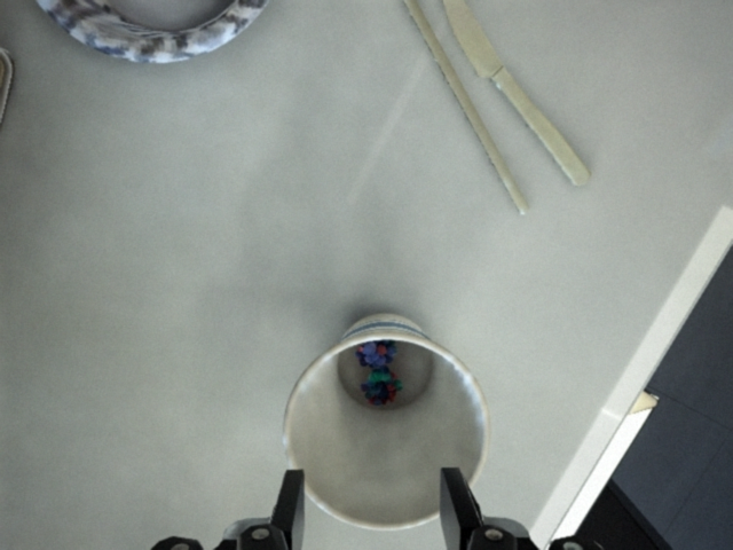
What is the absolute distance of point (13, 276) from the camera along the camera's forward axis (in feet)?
1.19

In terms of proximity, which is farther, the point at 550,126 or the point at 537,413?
the point at 537,413

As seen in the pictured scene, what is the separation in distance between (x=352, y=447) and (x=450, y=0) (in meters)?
0.25

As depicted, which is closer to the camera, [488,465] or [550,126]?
[550,126]

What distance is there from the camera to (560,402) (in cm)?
36.6

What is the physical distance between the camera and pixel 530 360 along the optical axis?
1.190 ft

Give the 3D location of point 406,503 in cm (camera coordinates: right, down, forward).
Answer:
(1.8, 10.4, 26.9)

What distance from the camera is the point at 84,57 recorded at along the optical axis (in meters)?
0.34

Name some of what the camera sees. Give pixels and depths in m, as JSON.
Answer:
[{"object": "beige knife", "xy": [486, 64], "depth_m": 0.338}, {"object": "chopstick", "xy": [496, 155], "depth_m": 0.344}]

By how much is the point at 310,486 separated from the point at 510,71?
0.25m

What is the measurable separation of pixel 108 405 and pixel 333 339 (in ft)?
0.49

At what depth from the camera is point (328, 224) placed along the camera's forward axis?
35.4cm

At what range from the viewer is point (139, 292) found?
36.1cm

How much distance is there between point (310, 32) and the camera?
340 mm

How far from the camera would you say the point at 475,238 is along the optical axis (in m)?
0.35

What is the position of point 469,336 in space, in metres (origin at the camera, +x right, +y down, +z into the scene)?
(0.063, 0.038, 0.361)

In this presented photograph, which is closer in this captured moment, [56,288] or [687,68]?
[687,68]

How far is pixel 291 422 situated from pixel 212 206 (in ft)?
0.51
